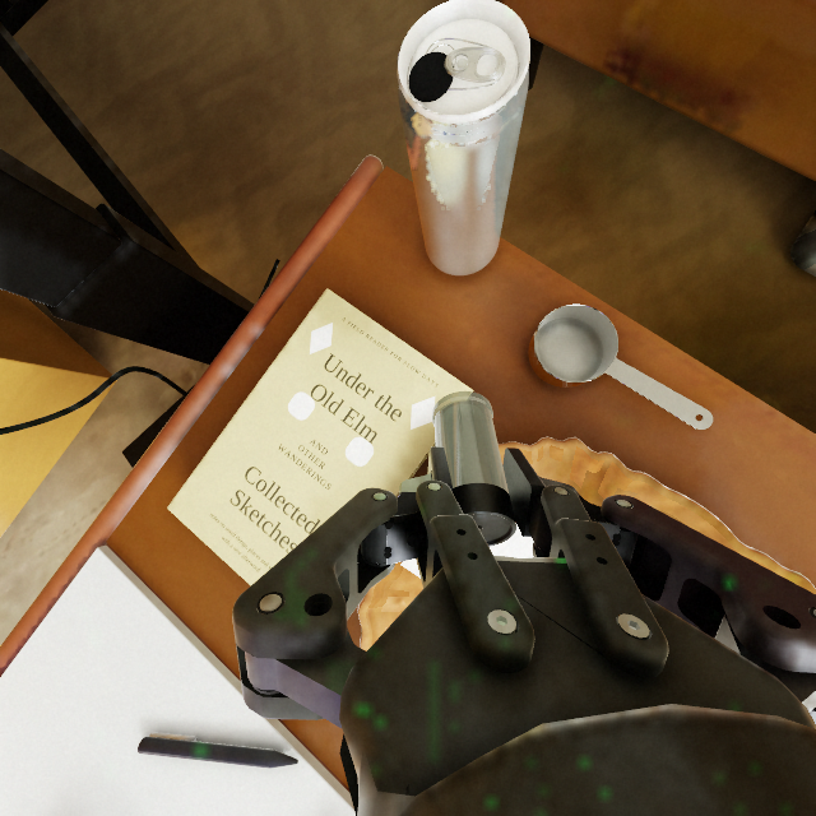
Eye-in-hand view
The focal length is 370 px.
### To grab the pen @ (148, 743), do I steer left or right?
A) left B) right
A)

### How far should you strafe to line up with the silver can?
left by 4 mm

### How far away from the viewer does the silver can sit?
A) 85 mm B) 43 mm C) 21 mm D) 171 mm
D)

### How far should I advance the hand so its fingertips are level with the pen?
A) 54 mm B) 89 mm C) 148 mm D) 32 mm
D)

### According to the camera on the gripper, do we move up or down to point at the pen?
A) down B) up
A)

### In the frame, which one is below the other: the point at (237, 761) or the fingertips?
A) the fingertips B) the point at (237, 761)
B)

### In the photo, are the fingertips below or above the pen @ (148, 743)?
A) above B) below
A)

